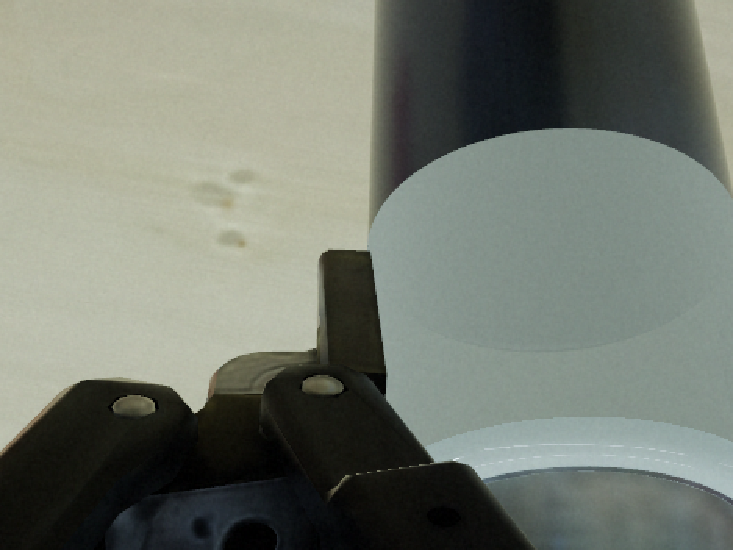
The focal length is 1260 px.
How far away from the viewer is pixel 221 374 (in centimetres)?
13.7

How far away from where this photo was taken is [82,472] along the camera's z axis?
10.7cm

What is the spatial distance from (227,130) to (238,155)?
0.45 inches

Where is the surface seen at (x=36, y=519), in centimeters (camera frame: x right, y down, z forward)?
(-2.6, 2.0, 10.0)

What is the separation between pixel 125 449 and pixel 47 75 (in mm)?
282

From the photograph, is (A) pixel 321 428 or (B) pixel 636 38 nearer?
(A) pixel 321 428

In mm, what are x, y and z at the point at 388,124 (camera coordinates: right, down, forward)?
(3, -20, 172)

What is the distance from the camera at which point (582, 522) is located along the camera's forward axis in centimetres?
12.7

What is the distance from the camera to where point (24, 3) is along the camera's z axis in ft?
1.15

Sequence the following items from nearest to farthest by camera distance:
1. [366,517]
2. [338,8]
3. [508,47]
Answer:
[366,517], [508,47], [338,8]

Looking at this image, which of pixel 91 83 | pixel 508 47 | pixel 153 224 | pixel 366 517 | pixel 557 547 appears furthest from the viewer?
pixel 153 224

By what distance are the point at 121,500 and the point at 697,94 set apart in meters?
0.10

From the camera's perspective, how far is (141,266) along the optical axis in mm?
445

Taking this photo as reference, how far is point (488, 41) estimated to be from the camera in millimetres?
164

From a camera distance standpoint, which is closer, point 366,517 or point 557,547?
point 366,517

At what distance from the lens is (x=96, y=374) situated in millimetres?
502

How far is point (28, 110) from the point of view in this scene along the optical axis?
1.260 feet

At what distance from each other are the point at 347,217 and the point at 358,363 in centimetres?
28.7

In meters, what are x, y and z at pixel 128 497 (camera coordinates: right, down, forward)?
(-0.021, 0.020, 0.110)

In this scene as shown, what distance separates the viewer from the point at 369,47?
1.183 feet

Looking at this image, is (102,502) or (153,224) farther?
(153,224)

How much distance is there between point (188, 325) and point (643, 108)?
1.097ft

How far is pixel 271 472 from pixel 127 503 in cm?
1.6
